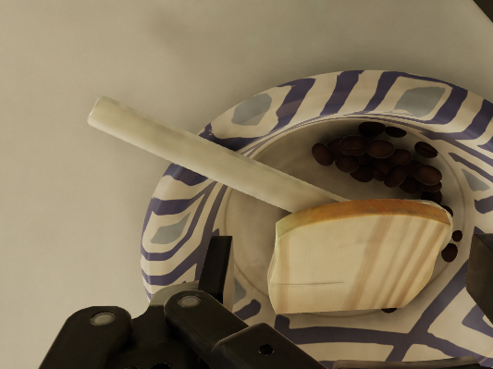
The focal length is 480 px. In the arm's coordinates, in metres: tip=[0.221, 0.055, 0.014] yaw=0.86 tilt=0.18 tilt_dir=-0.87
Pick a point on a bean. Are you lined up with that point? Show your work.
Bean: pixel (399, 175)
Where the gripper would land: (344, 237)
Error right in the picture ≈ 0.021 m
Error up in the picture ≈ 0.018 m
Picture right, in the arm's axes = (cos(yaw), sin(yaw)) = (cos(0.86), sin(0.86)) = (0.652, 0.758)
Picture up, in the arm's axes = (-sin(yaw), cos(yaw)) = (-0.758, 0.652)
Move = error right × picture right + error up × picture up = 0.021 × (0.652, 0.758) + 0.018 × (-0.758, 0.652) = (0.000, 0.028) m
Target = tip + move = (0.221, 0.055) + (0.000, 0.028) = (0.221, 0.083) m
Distance to move = √(0.000² + 0.028²) = 0.028 m
Lined up (within 0.02 m)? 0.028 ≥ 0.02, so no
